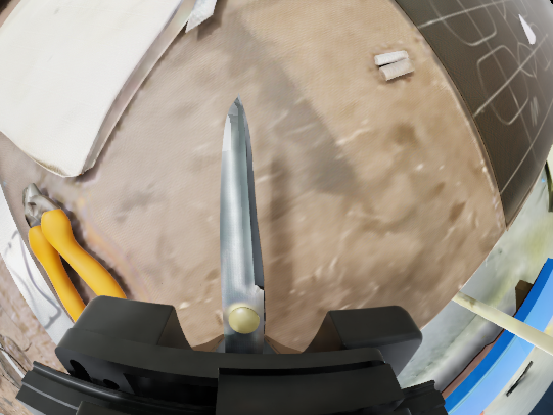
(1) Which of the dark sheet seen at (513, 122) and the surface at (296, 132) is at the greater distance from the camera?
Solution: the dark sheet seen at (513, 122)
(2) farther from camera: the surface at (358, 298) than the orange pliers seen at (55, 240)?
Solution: yes
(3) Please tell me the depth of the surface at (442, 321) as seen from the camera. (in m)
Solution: 1.260 meters
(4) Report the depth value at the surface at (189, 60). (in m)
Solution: 0.170 meters
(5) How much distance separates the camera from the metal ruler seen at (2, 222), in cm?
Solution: 14.1 centimeters
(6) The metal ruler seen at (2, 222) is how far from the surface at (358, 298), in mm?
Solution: 354 millimeters
